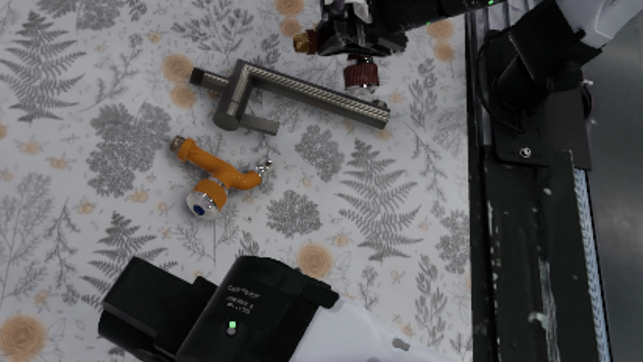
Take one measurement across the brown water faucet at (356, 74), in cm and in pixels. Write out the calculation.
Actual size ≈ 3.6 cm
Opposite edges: (343, 74), (377, 74)
Apparent size = 377 − 343 = 34 px
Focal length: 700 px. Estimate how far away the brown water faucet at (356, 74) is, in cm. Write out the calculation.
Depth = focal length × actual size / apparent size = 700 × 3.6 / 34 = 74.1 cm
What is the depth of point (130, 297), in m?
0.425
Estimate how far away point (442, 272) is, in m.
0.788
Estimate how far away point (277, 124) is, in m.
0.805
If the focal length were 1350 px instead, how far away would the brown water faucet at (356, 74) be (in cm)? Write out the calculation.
Depth = focal length × actual size / apparent size = 1350 × 3.6 / 34 = 142.9 cm
